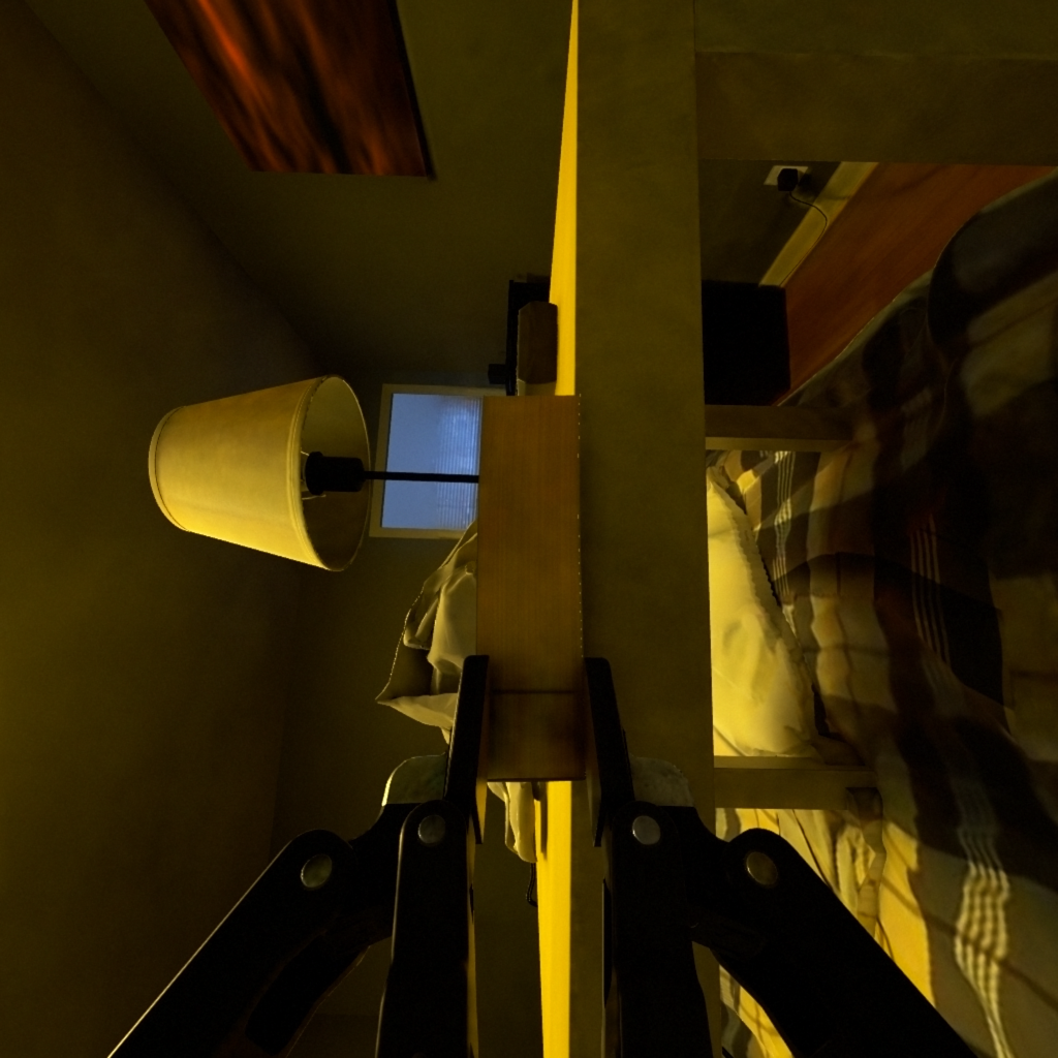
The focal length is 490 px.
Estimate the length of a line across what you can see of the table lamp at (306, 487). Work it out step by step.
Real size ≈ 22.1 cm
Edge pixels: (288, 557), (338, 375)
Size in pixels = sqrt((338 - 288)^2 + (557 - 375)^2) = 189 px
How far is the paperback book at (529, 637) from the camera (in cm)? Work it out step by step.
Real size ≈ 10.5 cm
Edge pixels: (527, 395), (531, 781)
Size in pixels = sqrt((531 - 527)^2 + (781 - 395)^2) = 386 px
Depth = focal length * real size / size in pixels = 490 * 10.5 / 386 = 13.3 cm
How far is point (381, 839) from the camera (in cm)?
9.1
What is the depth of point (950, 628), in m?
0.47
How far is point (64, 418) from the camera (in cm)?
140.5
